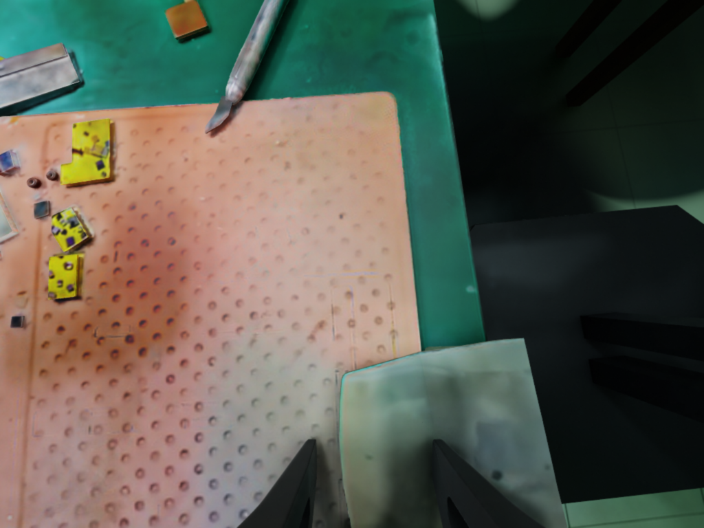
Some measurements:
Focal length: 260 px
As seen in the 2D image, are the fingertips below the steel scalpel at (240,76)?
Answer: Yes.
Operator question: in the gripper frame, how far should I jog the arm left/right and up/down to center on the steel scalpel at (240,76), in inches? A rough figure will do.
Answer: 2in left and 5in up.
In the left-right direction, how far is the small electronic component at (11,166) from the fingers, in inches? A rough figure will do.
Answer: 5in left.
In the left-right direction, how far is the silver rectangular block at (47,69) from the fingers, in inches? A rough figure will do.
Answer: 5in left.
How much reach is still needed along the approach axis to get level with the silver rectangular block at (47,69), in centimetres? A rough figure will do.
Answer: About 4cm.
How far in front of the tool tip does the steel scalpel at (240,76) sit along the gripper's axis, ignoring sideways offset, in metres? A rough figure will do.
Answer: About 0.03m.
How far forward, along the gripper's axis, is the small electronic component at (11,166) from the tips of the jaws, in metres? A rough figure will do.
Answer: About 0.03m.
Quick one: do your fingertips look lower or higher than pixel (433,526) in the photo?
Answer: Higher.
